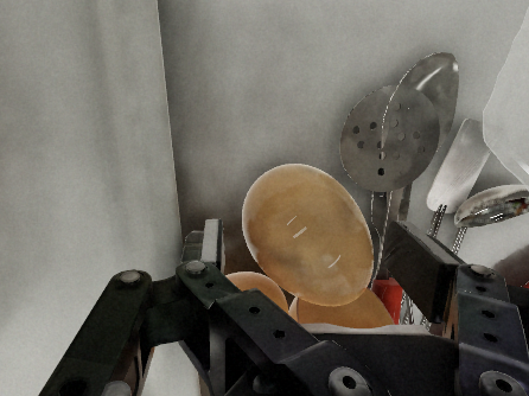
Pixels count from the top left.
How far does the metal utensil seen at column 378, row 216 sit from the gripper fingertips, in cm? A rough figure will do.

4 centimetres.

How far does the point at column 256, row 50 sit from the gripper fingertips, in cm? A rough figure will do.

8 centimetres.

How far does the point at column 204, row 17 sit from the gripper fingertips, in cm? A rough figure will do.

10 centimetres.

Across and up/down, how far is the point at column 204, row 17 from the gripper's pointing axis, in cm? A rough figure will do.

Left: 4 centimetres, then up: 9 centimetres.

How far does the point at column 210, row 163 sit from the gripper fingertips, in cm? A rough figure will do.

5 centimetres.

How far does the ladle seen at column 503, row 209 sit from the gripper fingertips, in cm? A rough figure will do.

11 centimetres.

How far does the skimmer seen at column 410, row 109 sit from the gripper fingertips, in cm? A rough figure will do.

7 centimetres.

